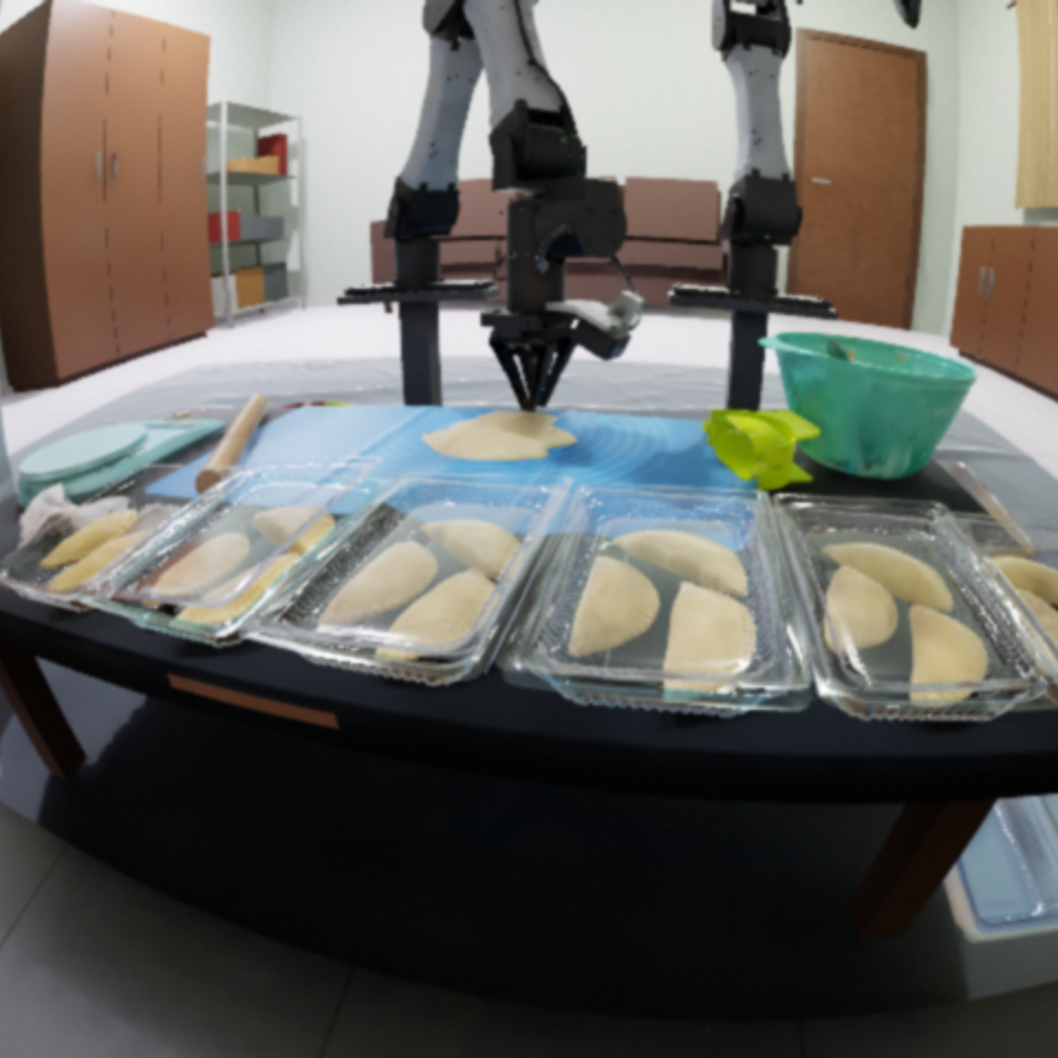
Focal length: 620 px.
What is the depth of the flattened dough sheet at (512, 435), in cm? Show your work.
Actual size ~ 14.0 cm
Endpoints: (423, 435), (572, 435)
Size in the image = 572 - 423 = 149 px
Depth = focal length * actual size / size in the image = 620 * 14.0 / 149 = 58.3 cm
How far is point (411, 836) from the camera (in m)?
0.434
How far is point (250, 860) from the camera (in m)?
0.392
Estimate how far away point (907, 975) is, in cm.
31.5
